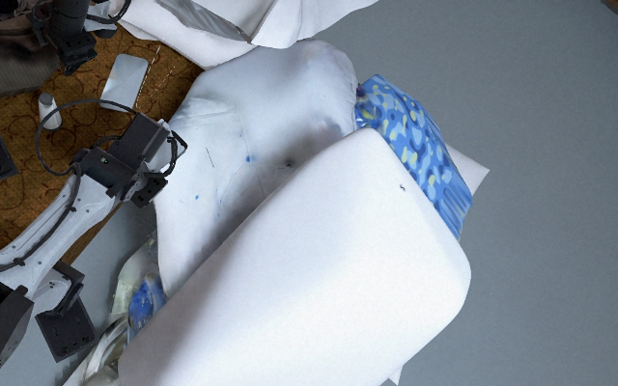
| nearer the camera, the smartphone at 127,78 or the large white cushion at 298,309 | the large white cushion |
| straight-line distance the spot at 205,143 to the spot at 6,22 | 0.502 m |
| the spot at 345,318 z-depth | 0.889 m |
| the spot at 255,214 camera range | 0.982 m |
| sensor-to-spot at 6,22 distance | 1.182 m |
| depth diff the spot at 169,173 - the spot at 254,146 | -0.295 m |
